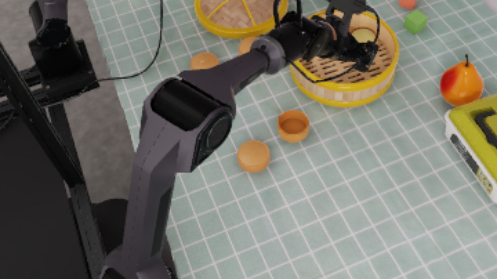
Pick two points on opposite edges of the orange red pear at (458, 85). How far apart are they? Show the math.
Physical size ≈ 7.9 cm
Edges: (442, 96), (478, 72)
Size in the image = √((478 − 442)² + (96 − 72)²) = 43 px
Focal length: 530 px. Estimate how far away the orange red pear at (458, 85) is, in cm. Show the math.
Depth = focal length × physical size / size in the image = 530 × 7.9 / 43 = 97.4 cm
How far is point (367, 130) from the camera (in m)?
1.034
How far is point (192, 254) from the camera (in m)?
0.907
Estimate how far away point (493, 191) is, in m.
0.909
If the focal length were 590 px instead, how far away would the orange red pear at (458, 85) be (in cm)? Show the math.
Depth = focal length × physical size / size in the image = 590 × 7.9 / 43 = 108.4 cm
